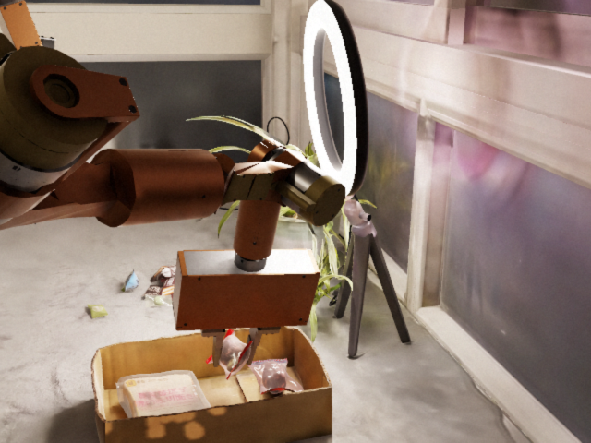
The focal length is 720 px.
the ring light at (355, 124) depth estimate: 84.6 cm
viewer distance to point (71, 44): 161.3 cm
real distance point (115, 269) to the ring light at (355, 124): 65.0 cm
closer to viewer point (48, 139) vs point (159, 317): point (48, 139)
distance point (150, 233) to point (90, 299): 33.1 cm
